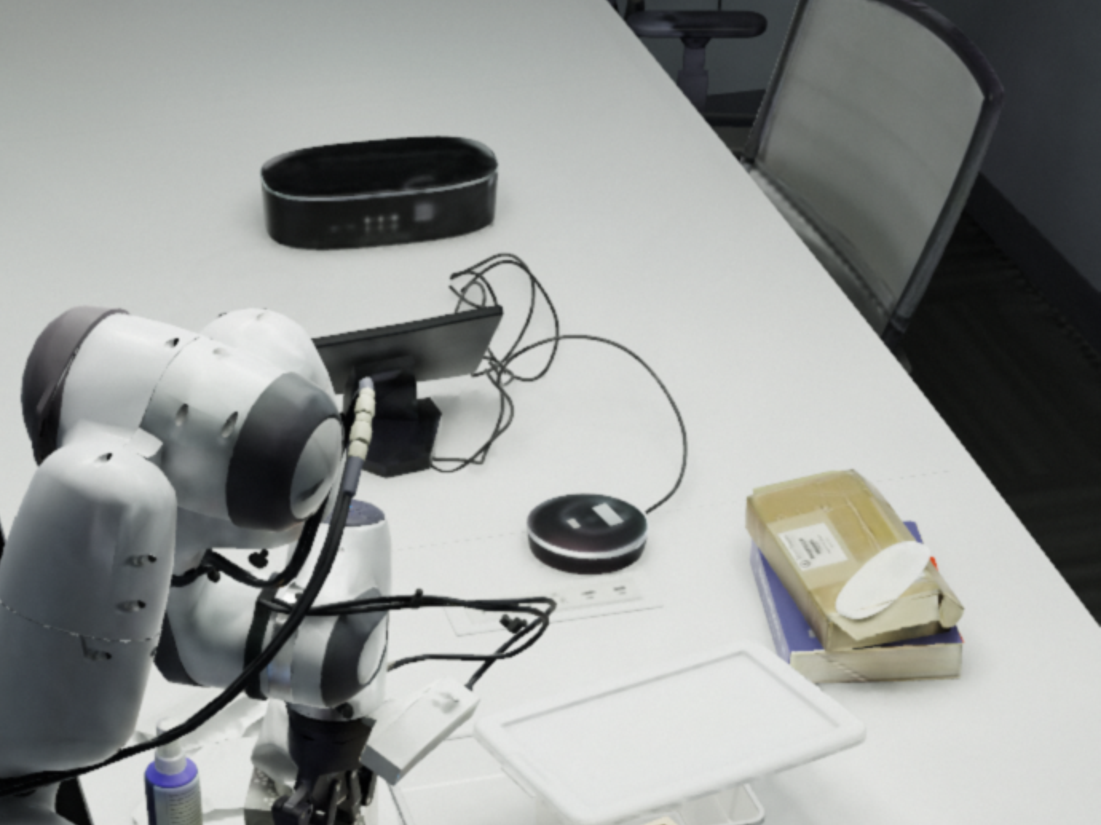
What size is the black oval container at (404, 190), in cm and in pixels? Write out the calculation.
Real span: about 32.1 cm
Edges: (263, 203), (497, 182)
Span in the image = sqrt((497 - 263)^2 + (203 - 182)^2) = 235 px
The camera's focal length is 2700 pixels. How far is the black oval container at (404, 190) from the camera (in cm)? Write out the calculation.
Distance = focal length * real span / span in the image = 2700 * 32.1 / 235 = 368.8 cm
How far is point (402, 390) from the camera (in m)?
3.229
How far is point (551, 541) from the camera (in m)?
3.028
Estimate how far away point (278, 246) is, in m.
3.706
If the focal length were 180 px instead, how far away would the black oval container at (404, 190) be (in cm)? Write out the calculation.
Distance = focal length * real span / span in the image = 180 * 32.1 / 235 = 24.6 cm
